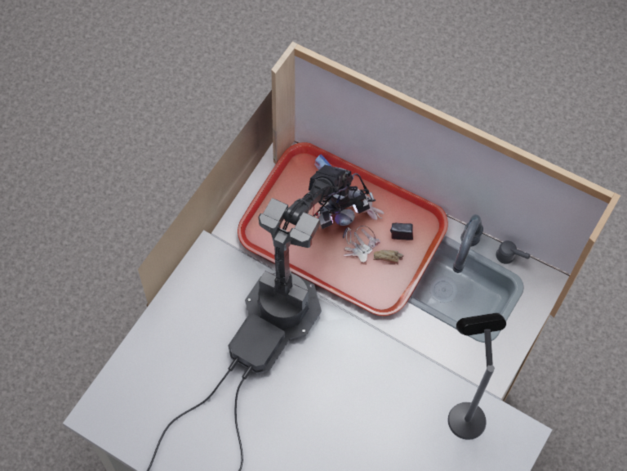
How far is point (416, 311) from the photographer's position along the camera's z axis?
99.31 inches

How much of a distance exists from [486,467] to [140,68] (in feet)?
6.052

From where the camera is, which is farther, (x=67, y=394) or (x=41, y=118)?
(x=41, y=118)

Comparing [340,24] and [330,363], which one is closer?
[330,363]

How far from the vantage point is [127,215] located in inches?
135.38

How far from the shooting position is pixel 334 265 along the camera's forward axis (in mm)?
2560

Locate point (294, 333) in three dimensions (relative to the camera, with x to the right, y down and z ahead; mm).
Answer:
(-40, 206, 2478)

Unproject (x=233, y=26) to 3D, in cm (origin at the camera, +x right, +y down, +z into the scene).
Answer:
(-25.6, -66.3, 373.4)

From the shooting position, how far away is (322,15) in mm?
3758

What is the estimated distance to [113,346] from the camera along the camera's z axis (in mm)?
3263

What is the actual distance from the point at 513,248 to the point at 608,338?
0.889 m

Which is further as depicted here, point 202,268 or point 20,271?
point 20,271

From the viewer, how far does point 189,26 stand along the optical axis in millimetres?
3731

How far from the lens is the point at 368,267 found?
255.9 cm

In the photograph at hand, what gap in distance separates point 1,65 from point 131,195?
627 millimetres

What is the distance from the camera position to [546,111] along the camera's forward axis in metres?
3.613

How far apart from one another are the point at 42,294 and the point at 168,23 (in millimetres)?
985
